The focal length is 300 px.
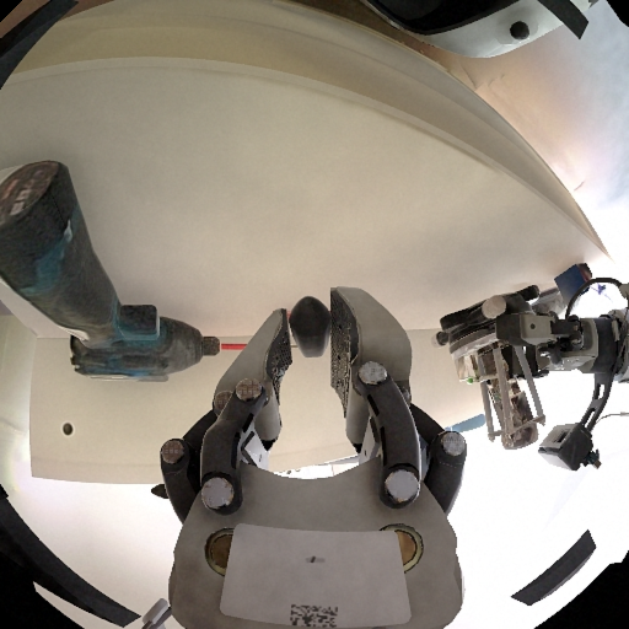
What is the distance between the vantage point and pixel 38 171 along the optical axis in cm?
7.6

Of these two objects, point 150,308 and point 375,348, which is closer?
point 375,348

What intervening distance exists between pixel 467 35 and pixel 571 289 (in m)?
0.520

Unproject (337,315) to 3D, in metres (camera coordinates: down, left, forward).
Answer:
(0.000, -0.008, 0.102)

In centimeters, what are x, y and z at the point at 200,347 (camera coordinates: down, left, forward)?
(2.7, 9.5, 23.5)

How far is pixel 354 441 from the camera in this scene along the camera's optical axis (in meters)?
0.108

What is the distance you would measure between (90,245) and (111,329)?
6.9cm

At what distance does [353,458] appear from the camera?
316 mm

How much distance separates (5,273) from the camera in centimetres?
8.2

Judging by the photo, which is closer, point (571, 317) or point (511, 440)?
point (571, 317)

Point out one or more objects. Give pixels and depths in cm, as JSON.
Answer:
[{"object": "teal cordless drill", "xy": [42, 224], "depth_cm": 7.7}, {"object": "dark pointed capsule", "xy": [313, 339], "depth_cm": 13.0}]

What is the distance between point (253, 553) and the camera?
0.052 metres

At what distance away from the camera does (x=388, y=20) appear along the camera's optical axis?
36.7 centimetres

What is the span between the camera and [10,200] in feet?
0.216

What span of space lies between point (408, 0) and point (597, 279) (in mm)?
637

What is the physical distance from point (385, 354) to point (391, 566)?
0.061 m

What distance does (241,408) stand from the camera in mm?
79

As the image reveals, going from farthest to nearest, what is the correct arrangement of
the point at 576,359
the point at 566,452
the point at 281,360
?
the point at 576,359
the point at 566,452
the point at 281,360
